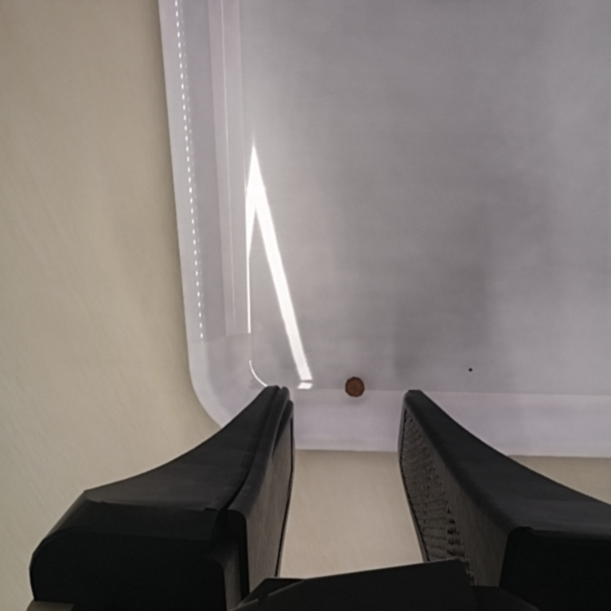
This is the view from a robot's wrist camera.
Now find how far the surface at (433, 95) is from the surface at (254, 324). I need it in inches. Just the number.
3.7
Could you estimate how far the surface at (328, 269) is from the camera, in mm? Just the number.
135
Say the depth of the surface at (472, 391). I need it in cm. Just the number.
14.6
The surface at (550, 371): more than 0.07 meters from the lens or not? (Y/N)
Y
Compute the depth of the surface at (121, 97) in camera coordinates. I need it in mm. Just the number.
126
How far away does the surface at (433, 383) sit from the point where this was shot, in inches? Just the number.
5.7
